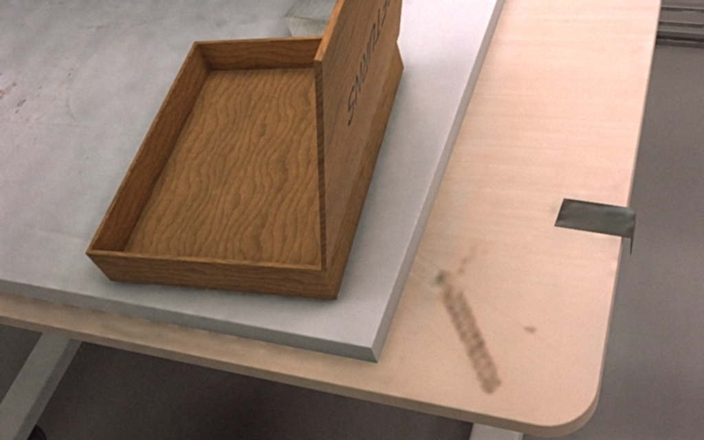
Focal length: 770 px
In this picture, how far from the camera is the box at (287, 188) (cm)? Digits only. 51.1
Estimate the real-world distance between the point at (179, 199) and the box at (287, 188). Use cm. Digits only. 7.8
nearer the camera? the point at (179, 199) or the point at (92, 54) point at (179, 199)
If I'm looking through this camera, how far away is the point at (328, 15) (cm)? Digits only. 58.1
Of the point at (634, 252) and the point at (476, 399), which one is farther from the camera? point at (634, 252)
